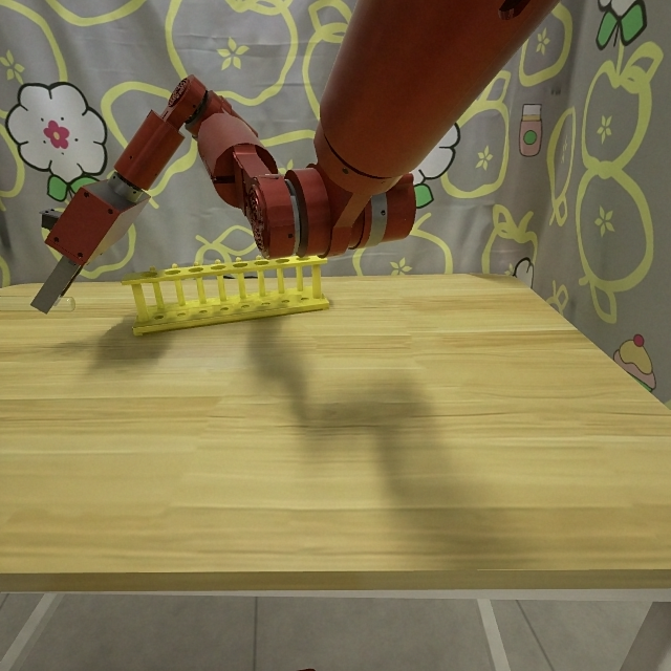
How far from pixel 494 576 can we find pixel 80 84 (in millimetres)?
874

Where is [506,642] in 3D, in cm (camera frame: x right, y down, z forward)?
(36.6, 65.5, 91.3)

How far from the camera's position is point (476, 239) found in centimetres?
78.6

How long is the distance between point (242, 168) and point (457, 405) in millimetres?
302

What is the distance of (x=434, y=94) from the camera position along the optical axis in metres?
0.173

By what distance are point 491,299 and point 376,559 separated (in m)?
0.508

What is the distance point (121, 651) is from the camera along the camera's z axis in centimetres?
91.8

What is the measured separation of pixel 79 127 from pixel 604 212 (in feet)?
2.649

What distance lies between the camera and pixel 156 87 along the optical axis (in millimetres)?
718

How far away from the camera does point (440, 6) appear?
14.0 cm

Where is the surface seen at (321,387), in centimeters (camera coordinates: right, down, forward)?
(-1.6, 5.8, 47.5)

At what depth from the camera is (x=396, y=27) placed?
0.507 ft

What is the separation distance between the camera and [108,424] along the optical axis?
1.400 feet

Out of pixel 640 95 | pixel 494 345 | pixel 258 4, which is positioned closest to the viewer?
pixel 640 95

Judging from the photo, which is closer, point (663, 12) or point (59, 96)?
point (663, 12)

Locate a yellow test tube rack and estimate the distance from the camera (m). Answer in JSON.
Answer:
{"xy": [257, 309], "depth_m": 0.648}

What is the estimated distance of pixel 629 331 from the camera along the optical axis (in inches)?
18.59

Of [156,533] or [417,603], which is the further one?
[417,603]
